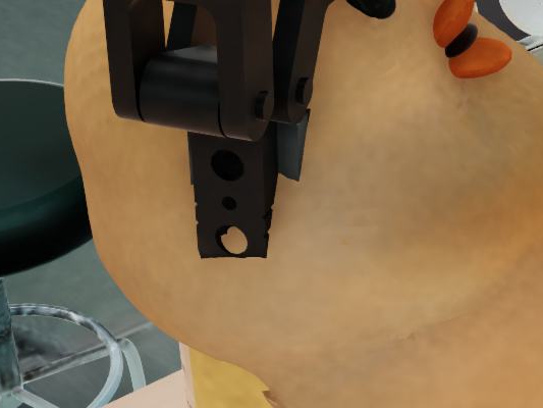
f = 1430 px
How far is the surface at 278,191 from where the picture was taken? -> 10.3 inches.
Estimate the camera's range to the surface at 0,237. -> 52.9 inches.
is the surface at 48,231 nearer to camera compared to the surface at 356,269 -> Nope.
